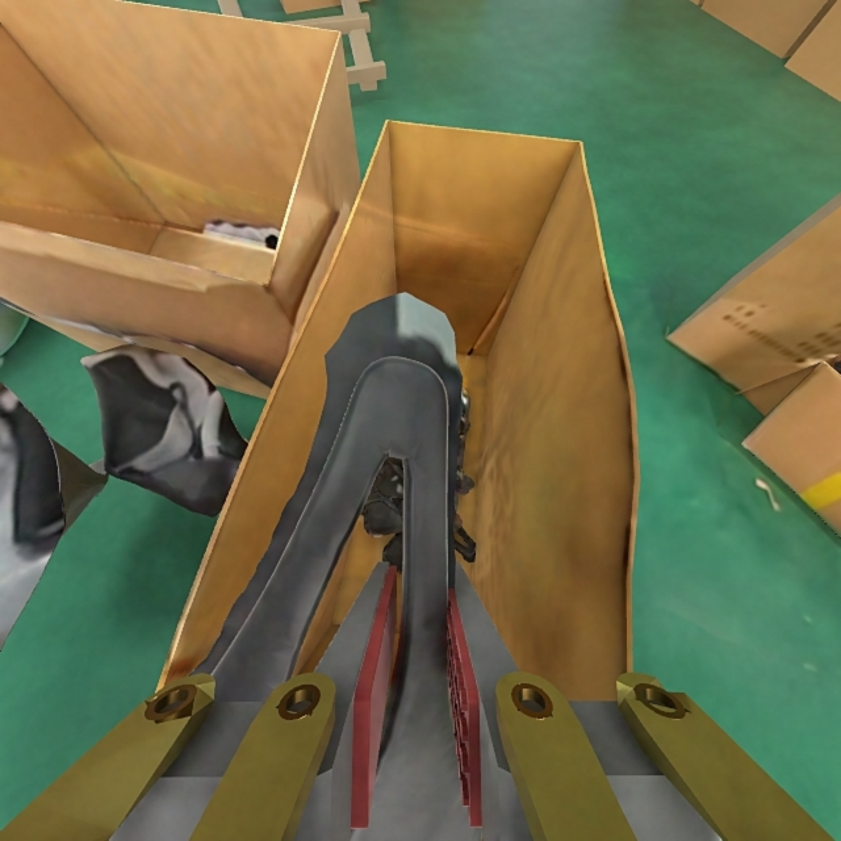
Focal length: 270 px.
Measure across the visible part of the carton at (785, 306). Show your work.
Physical span: about 33.8 cm
Endpoints: (751, 263), (827, 359)
Apparent span = sqrt((827 - 751)^2 + (359 - 263)^2) = 122 px
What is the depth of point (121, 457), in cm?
41.4
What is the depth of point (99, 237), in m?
0.858
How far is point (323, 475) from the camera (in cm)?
7.5
